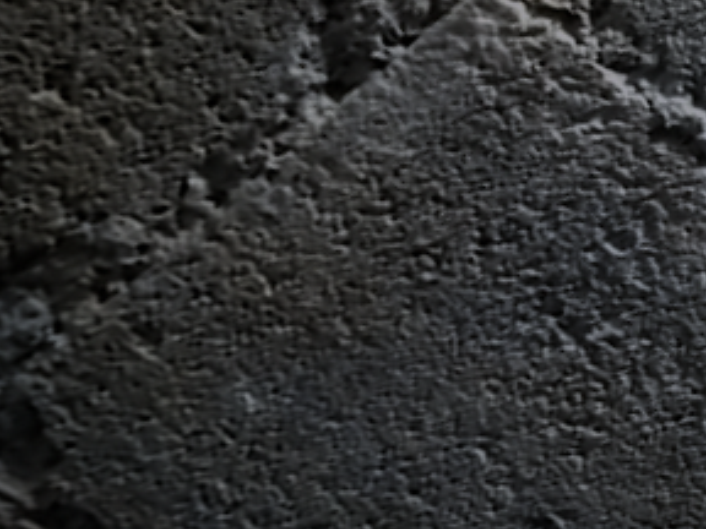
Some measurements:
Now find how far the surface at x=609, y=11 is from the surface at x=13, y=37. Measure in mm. 128
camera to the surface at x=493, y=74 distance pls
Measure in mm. 307
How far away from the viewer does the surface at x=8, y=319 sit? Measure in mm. 367
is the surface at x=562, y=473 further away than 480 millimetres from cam no
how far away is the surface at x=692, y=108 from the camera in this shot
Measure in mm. 305
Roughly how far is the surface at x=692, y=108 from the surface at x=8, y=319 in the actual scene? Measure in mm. 175
